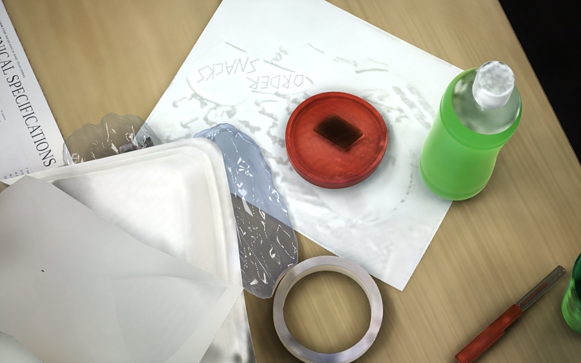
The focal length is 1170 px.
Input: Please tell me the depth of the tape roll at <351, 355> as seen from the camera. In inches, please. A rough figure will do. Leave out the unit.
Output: 39
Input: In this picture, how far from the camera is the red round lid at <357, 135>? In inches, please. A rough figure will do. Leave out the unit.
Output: 42
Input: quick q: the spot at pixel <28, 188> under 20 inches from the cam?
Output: no
